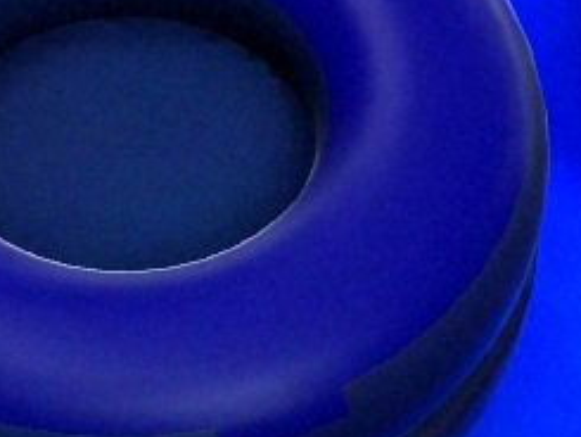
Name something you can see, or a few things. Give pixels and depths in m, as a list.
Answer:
- dark blue ear cup (143, 98): 0.350 m

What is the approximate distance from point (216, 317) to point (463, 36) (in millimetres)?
40

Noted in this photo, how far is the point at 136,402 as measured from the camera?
31.5 centimetres

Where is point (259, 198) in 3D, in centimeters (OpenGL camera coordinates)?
(-0.3, 0.2, -34.3)

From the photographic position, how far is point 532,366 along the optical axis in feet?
1.220

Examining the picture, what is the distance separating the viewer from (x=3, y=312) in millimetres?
319

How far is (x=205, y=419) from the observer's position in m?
0.316

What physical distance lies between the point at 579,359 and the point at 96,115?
60mm

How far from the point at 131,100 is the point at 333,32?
2.2cm

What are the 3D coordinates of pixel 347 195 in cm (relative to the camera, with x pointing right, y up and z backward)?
(0.5, 0.2, -32.9)

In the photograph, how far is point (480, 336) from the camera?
12.95 inches

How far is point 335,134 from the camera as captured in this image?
1.105 feet

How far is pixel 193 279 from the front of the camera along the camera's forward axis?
32.3cm

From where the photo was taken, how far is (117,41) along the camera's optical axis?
13.96 inches
